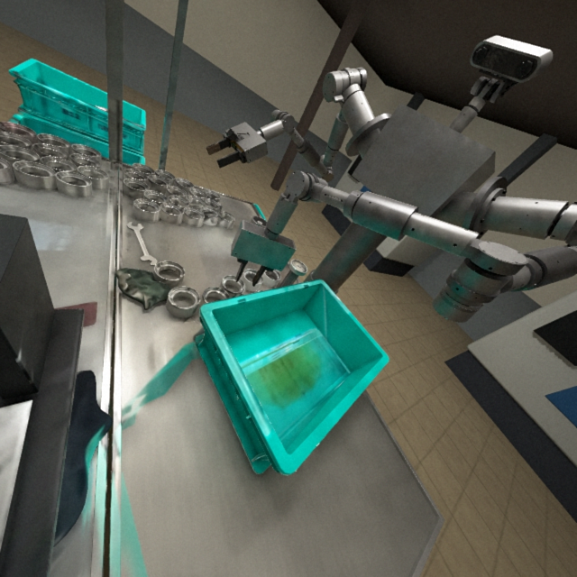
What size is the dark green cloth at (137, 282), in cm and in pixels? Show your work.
True span ≈ 12.5 cm
Opposite edges: (119, 269), (162, 301)
Span in pixels = √((162 - 119)² + (301 - 269)²) = 54 px
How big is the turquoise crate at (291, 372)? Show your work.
True span ≈ 32.1 cm
Opposite edges: (264, 290), (329, 431)
Span in pixels = √((329 - 264)² + (431 - 290)²) = 155 px
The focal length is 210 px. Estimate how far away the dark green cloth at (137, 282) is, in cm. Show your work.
Distance from the camera = focal length × true span / span in pixels = 210 × 12.5 / 54 = 48.6 cm
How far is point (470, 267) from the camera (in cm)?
30.6
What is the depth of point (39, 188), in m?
0.562
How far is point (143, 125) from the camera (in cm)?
106.0
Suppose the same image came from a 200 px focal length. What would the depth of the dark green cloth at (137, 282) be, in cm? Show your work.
Distance from the camera = focal length × true span / span in pixels = 200 × 12.5 / 54 = 46.3 cm
